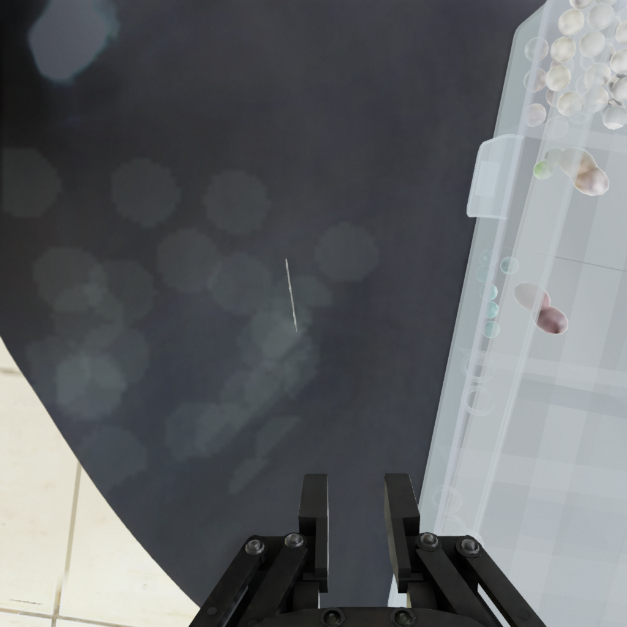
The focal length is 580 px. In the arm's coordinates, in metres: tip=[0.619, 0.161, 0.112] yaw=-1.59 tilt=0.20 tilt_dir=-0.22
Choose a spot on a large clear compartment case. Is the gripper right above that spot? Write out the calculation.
Large clear compartment case: at (504, 165)
Going straight down, the gripper lands at: (336, 391)
Offset right in the image ~ 0.061 m
Offset up in the image ~ 0.105 m
Image right, in the arm's axes = (cos(yaw), sin(yaw)) = (cos(-1.59), sin(-1.59)) = (-0.019, -1.000)
Image up, in the arm's axes = (-sin(yaw), cos(yaw)) = (1.000, -0.019)
Move = offset right * image right + offset up * image up = 0.061 * (-0.019, -1.000) + 0.105 * (1.000, -0.019) = (0.104, -0.063) m
Target = tip + move = (0.619, 0.161) + (0.104, -0.063) = (0.723, 0.098) m
Length of the move = sqrt(0.104**2 + (-0.063)**2) = 0.122 m
Lined up (within 0.02 m)? 0.122 >= 0.02, so no
